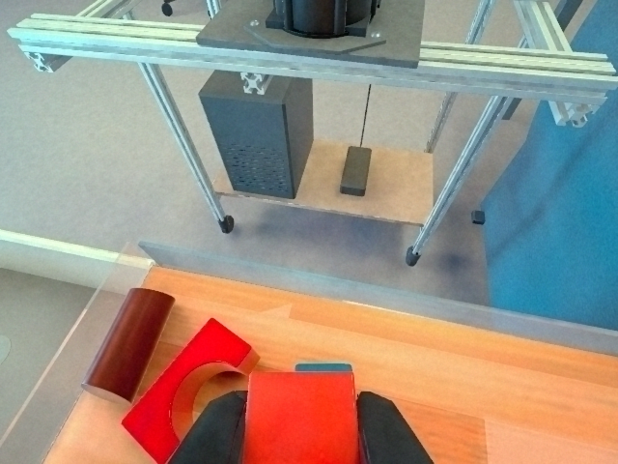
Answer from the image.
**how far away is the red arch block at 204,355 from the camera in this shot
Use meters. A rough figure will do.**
Roughly 0.15 m.

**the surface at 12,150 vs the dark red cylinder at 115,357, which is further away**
The surface at 12,150.

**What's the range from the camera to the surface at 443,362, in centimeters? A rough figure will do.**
Approximately 18 cm.

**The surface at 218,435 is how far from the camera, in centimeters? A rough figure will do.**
7 cm, roughly.

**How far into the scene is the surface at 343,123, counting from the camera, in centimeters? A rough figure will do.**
Around 113 cm.

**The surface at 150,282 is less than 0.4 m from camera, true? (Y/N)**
Y

